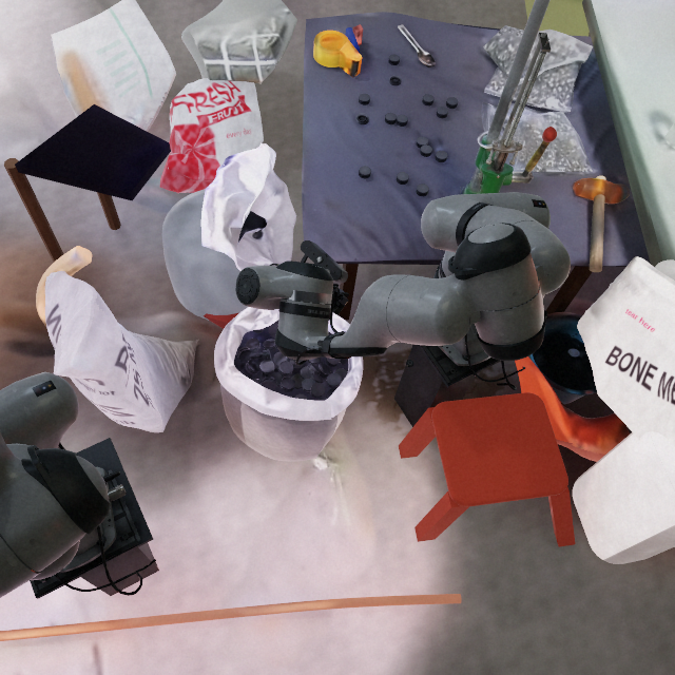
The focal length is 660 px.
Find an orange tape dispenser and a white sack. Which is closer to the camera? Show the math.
Orange tape dispenser: at (326, 54), depth: about 199.6 cm
White sack: at (237, 198), depth: about 160.9 cm
Comparison: 160.9 < 199.6
Answer: white sack
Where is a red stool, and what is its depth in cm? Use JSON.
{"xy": [515, 446], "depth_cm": 163.8}
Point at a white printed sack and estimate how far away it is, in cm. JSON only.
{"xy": [153, 382], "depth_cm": 174.2}
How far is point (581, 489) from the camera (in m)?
1.829
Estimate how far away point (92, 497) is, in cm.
74.2
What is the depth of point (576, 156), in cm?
189.6
